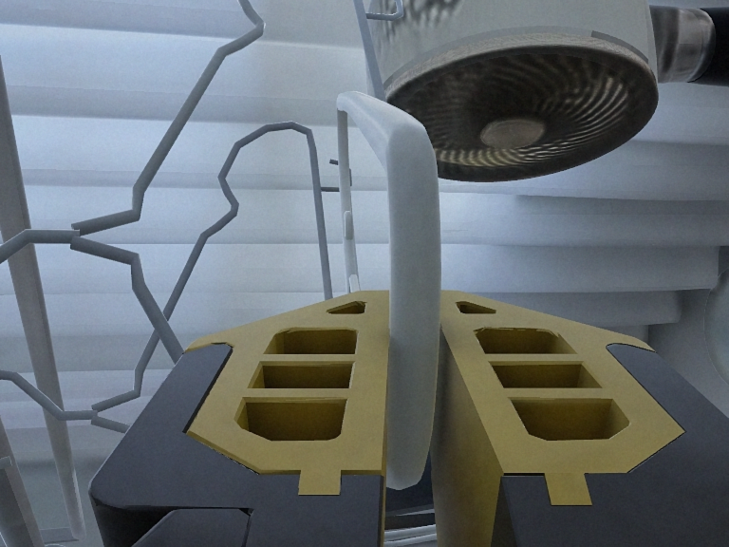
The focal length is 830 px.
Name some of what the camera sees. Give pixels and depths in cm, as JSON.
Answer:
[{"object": "white plastic hanger", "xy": [417, 336], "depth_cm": 10.5}, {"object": "grey wire hanger", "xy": [223, 171], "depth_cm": 56.4}]

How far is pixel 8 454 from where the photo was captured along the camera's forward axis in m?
0.493

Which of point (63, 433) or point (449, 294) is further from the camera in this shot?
point (63, 433)

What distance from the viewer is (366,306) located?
0.398 feet

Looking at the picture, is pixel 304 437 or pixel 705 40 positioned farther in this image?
pixel 705 40

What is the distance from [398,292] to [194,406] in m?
0.030

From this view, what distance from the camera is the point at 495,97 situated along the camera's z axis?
0.714 m

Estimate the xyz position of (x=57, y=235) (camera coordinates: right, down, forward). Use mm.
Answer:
(-121, -15, 328)

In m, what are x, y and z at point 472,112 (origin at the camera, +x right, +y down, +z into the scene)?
(0.095, -0.142, 0.735)

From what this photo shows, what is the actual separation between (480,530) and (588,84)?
2.210 feet

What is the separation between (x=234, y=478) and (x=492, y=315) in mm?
54

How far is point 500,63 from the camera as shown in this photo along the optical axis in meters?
0.680

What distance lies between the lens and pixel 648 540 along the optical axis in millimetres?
67

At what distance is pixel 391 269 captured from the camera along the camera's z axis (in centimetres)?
10.5

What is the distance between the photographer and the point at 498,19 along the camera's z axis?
2.131 feet

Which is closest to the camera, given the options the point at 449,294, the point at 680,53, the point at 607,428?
the point at 607,428

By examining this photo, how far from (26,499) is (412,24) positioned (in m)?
0.465

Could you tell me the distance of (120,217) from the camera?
1.116ft
